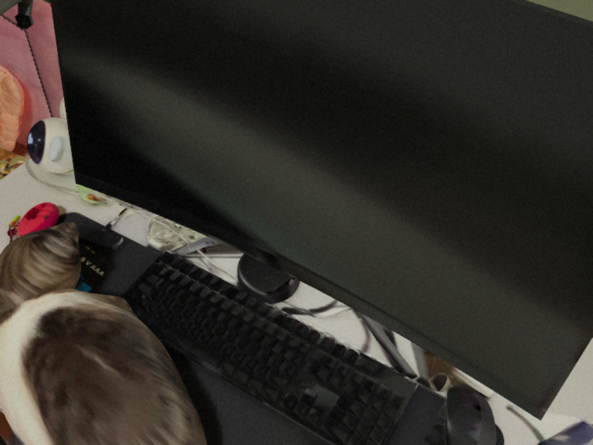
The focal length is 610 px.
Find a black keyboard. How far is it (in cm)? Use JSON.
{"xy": [359, 396], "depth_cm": 82.4}
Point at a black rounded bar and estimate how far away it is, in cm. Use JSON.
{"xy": [84, 233], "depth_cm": 103.3}
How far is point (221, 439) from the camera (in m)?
0.806
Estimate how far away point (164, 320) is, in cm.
90.8
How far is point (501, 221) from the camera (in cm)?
62.9
